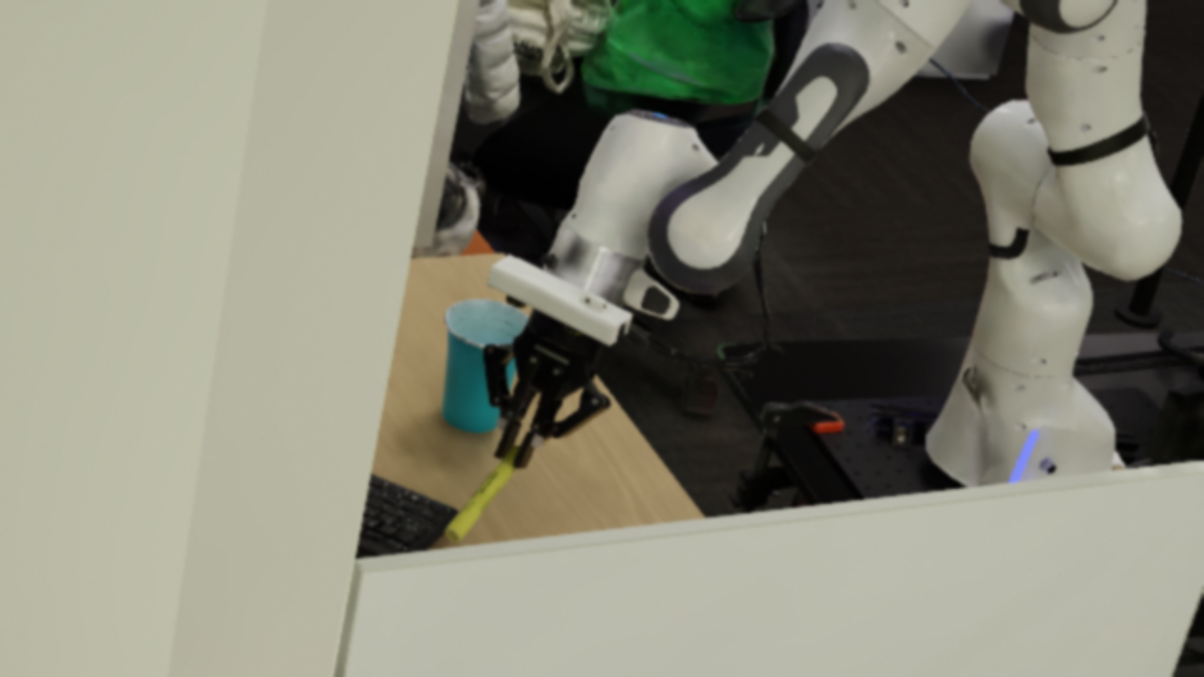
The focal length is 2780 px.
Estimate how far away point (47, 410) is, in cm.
141.4
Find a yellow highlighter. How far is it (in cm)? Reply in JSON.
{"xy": [465, 514], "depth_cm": 258.8}
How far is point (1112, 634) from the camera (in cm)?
214.1
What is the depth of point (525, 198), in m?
4.121
